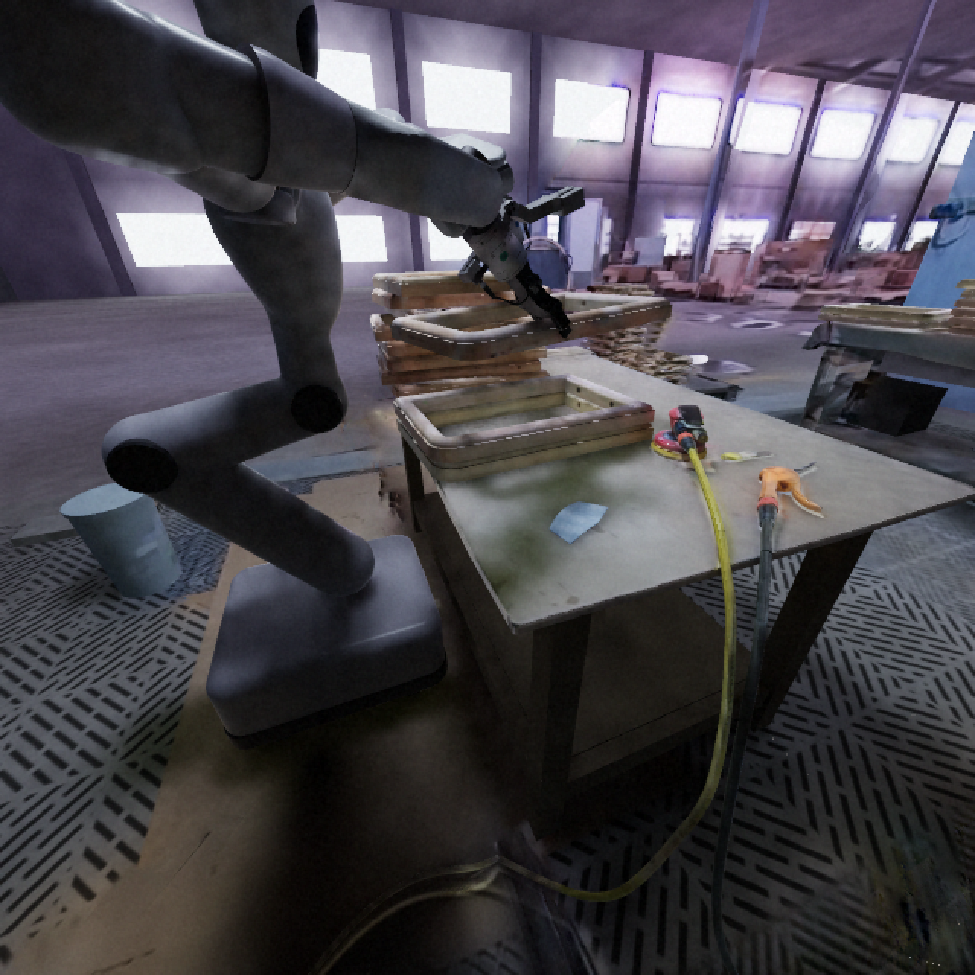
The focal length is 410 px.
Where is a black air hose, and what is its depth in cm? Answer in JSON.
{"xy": [741, 739], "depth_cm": 49.5}
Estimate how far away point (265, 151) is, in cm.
34.3
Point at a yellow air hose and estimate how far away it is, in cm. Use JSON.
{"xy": [715, 770], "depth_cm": 49.7}
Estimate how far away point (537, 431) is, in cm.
76.1
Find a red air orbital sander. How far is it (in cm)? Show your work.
Pixel: (680, 436)
Edge pixels: (679, 405), (679, 461)
Span in the image = 461 − 405 = 56 px
True span ≈ 10.8 cm
Depth = focal length × true span / span in the image = 410 × 10.8 / 56 = 79.1 cm
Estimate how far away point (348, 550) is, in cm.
108.5
